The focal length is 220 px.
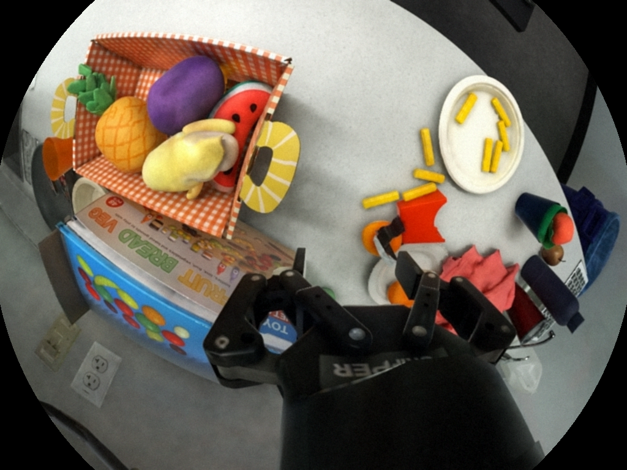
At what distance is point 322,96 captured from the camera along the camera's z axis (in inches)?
9.09

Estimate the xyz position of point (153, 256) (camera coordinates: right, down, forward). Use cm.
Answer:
(-15.7, 2.1, 17.8)

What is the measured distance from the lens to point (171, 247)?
0.201 meters

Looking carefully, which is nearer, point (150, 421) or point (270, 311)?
point (270, 311)

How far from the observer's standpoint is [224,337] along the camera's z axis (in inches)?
2.86

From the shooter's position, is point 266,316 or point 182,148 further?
point 182,148

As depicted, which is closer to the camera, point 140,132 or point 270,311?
point 270,311

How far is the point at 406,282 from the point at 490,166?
281mm

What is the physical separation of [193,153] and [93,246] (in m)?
0.138

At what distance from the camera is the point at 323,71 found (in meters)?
0.214

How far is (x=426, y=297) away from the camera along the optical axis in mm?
93

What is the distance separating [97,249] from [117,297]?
2.26 inches

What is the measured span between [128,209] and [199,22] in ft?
0.851

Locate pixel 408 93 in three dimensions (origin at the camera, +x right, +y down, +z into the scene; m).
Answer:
(0.121, -0.180, 0.223)

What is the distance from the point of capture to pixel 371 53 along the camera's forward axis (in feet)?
0.652

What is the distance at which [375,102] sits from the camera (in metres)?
0.232

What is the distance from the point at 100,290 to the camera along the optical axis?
0.162m
